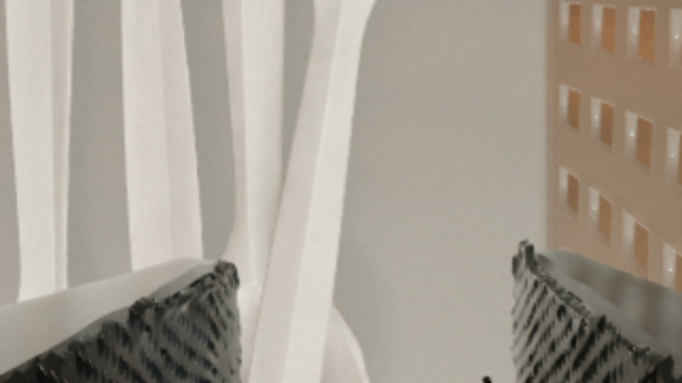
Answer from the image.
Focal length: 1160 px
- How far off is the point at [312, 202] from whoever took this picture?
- 17.9cm or so.
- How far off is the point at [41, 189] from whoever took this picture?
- 19.4cm or so.
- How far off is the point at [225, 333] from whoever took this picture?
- 9.4cm or so.
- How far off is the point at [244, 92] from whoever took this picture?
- 18.3cm or so.
